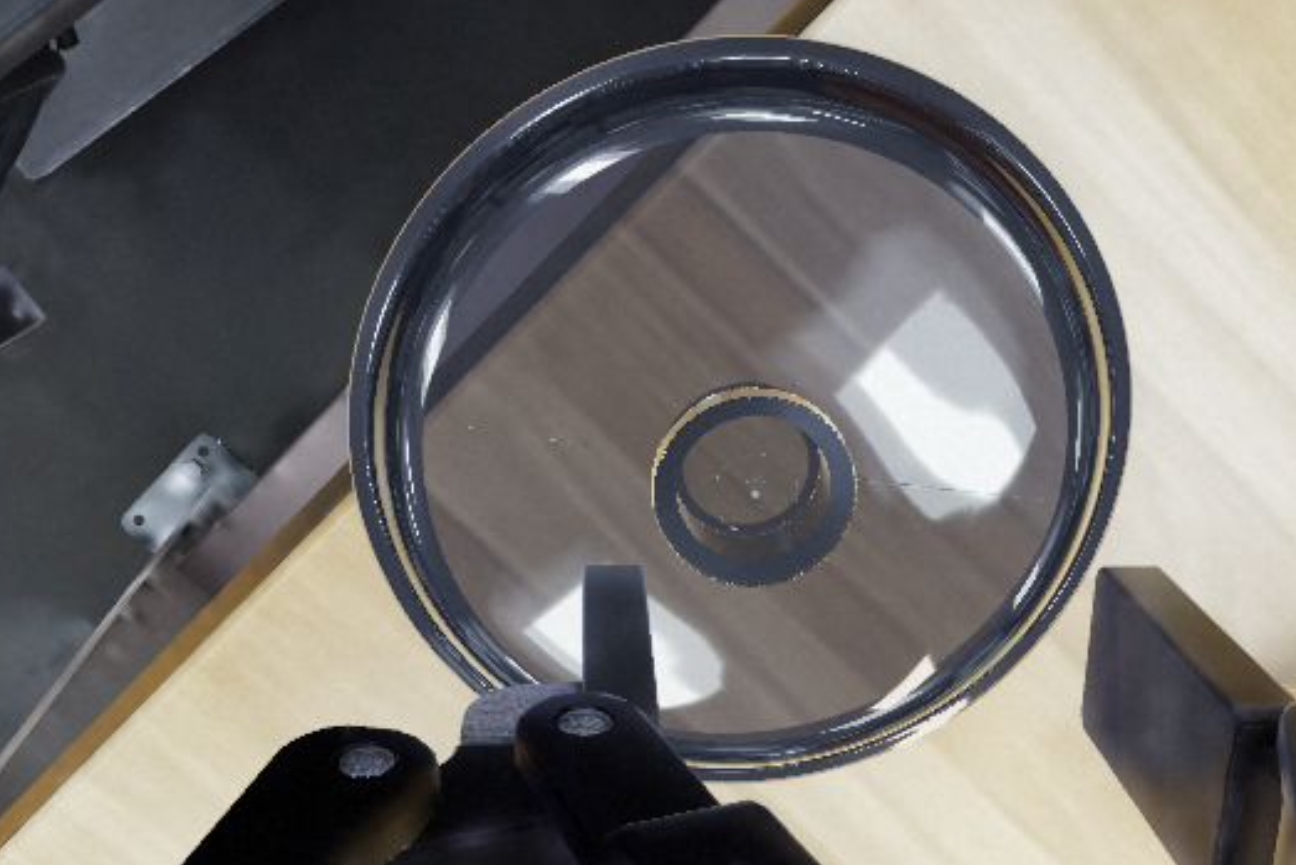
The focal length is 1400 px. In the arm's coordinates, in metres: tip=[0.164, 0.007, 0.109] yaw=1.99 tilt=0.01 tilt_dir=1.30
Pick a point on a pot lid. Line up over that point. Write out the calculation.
Pot lid: at (657, 390)
Where the gripper would land: (820, 534)
Error right in the image ≈ -0.023 m
Error up in the image ≈ 0.018 m
Image right, in the arm's axes = (cos(yaw), sin(yaw)) = (cos(1.99), sin(1.99)) = (-0.407, 0.913)
Image up, in the arm's axes = (-sin(yaw), cos(yaw)) = (-0.913, -0.407)
Move = error right × image right + error up × image up = -0.023 × (-0.407, 0.913) + 0.018 × (-0.913, -0.407) = (-0.007, -0.028) m
Target = tip + move = (0.164, 0.007) + (-0.007, -0.028) = (0.157, -0.021) m
Length of the move = √((-0.007)² + (-0.028)²) = 0.029 m
Lined up already (within 0.02 m)? 0.029 ≥ 0.02, so no
